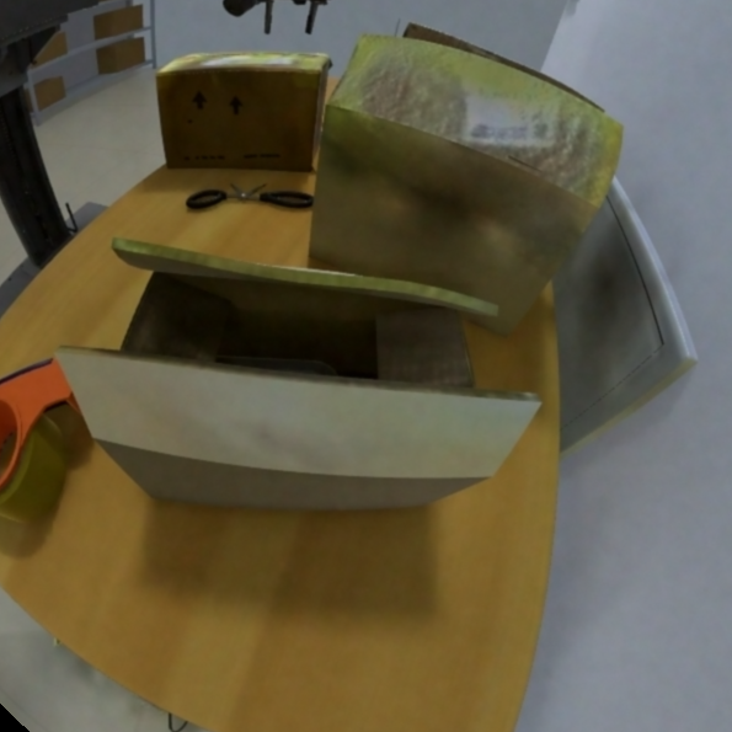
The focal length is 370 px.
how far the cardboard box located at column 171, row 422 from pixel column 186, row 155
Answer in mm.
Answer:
I get 473 millimeters.
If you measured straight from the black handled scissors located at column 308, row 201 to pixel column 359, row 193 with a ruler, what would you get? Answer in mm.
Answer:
Close to 155 millimeters.
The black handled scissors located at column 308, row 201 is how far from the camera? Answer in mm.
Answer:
It's about 414 millimeters away.
